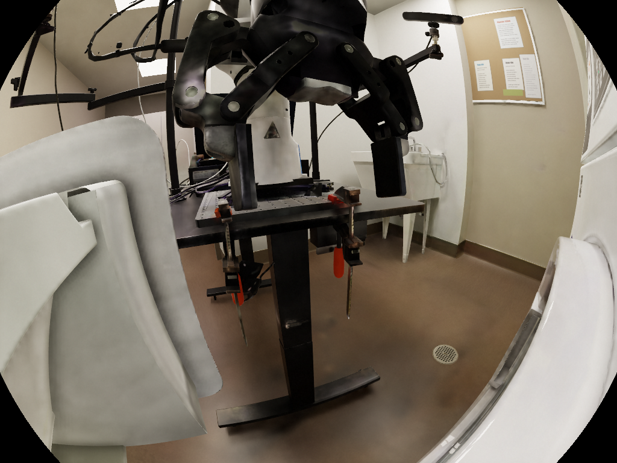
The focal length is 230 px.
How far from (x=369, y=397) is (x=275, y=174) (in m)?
0.856

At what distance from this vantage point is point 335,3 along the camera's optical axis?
0.085 meters

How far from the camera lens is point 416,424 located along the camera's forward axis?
22.44 inches

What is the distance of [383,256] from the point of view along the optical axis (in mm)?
1952

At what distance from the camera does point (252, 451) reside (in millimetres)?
512

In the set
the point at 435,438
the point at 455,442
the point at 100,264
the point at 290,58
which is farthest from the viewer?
the point at 435,438

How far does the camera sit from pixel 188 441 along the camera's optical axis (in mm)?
507

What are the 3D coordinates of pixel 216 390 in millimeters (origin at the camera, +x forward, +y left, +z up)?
(67, 33, -58)

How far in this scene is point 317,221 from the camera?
0.375 meters

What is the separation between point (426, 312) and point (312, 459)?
99.9cm

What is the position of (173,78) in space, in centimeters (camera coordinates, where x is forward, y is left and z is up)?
(51.2, 40.5, 46.0)

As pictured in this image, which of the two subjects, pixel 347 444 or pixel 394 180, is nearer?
pixel 394 180

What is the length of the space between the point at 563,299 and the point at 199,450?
0.962 meters

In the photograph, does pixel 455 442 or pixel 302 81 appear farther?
pixel 455 442

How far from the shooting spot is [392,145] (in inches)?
5.11

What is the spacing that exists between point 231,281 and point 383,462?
755mm

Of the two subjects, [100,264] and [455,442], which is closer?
[100,264]

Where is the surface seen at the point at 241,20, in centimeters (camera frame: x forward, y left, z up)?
(13.4, 5.7, 17.8)

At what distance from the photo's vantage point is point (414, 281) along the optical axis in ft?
5.006

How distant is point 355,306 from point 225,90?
67.07 inches

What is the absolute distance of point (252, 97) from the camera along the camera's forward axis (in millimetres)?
86

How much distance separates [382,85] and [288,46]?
0.194 feet

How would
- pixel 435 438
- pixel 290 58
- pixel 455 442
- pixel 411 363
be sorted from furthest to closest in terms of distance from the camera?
pixel 411 363, pixel 435 438, pixel 455 442, pixel 290 58
